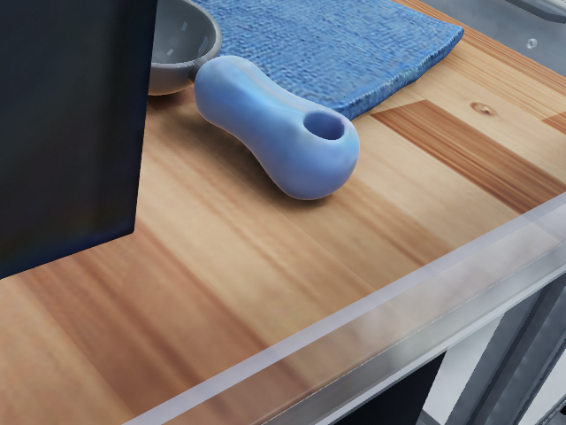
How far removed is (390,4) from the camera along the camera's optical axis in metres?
0.291

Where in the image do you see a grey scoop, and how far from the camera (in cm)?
(264,115), 17.5 cm

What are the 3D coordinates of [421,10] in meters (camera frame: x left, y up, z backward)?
(-0.059, 0.086, -0.321)

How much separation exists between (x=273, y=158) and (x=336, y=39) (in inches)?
3.67

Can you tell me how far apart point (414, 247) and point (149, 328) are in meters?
0.069

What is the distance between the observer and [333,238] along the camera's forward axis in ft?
0.559

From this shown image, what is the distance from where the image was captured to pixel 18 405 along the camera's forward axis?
115 mm

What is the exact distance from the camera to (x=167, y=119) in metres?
0.196

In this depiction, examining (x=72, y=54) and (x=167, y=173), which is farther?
(x=167, y=173)

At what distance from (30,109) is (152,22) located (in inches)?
1.03

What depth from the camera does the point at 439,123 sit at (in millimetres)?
233

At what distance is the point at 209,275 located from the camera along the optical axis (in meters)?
0.150

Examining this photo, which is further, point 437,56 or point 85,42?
point 437,56

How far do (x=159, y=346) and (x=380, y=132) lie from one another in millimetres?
111

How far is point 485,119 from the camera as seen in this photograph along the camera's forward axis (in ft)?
0.801

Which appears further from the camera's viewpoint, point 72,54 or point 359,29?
point 359,29

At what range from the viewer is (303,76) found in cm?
22.1

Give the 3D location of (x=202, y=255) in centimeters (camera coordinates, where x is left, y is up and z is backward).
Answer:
(1.7, -0.9, -15.5)
